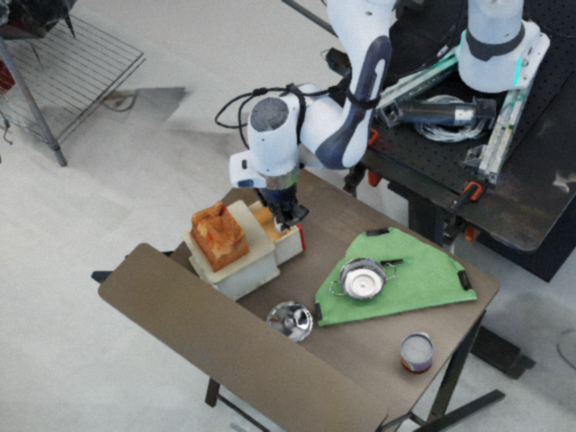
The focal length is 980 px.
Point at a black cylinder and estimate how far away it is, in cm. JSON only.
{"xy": [482, 116], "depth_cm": 209.7}
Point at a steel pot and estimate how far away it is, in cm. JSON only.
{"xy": [354, 281], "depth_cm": 206.5}
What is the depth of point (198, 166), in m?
3.178
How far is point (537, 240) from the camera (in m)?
2.003
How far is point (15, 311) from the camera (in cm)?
295.2
